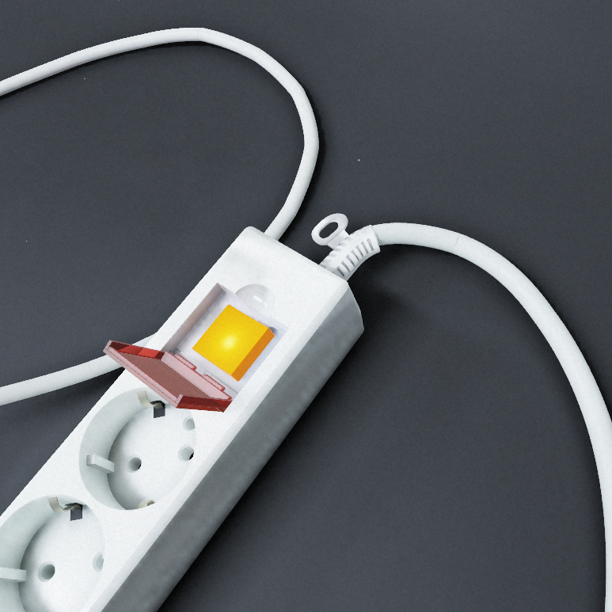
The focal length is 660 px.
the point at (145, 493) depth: 22.7 cm
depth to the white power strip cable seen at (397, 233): 25.4 cm
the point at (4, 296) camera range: 30.6 cm
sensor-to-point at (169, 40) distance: 34.9 cm
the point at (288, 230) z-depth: 28.8 cm
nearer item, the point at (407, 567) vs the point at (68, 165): The point at (407, 567)
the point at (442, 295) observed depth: 25.9 cm
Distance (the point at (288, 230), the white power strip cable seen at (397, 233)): 5.5 cm
